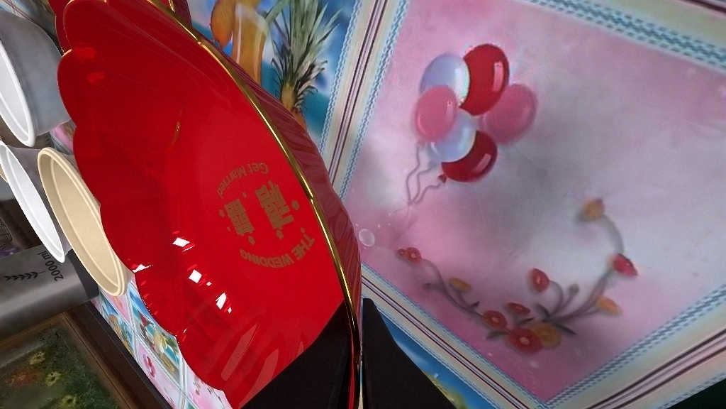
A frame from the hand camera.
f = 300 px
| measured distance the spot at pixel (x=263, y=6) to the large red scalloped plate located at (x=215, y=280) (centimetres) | 17 |
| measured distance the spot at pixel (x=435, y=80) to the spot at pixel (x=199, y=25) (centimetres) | 14 |
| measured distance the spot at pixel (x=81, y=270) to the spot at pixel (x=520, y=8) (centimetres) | 73 |
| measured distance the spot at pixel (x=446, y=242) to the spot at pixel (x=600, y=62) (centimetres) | 8 |
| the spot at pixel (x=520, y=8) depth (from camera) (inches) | 4 |
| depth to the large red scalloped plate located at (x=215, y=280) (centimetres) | 22 |
